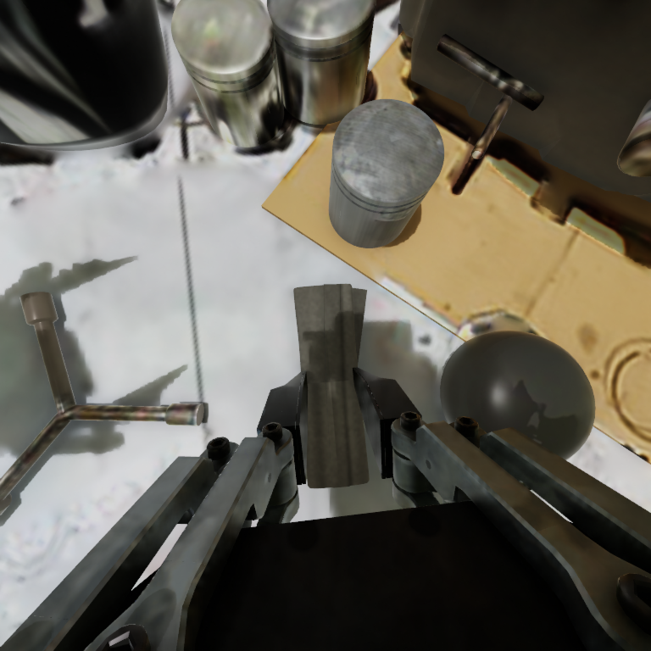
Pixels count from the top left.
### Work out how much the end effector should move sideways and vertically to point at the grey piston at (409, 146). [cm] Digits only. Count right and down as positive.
3.7, -10.9

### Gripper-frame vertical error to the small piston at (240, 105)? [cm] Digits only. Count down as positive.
-14.8

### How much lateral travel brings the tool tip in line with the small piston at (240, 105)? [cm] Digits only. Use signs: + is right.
-5.0

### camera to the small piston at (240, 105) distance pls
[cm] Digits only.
15.6

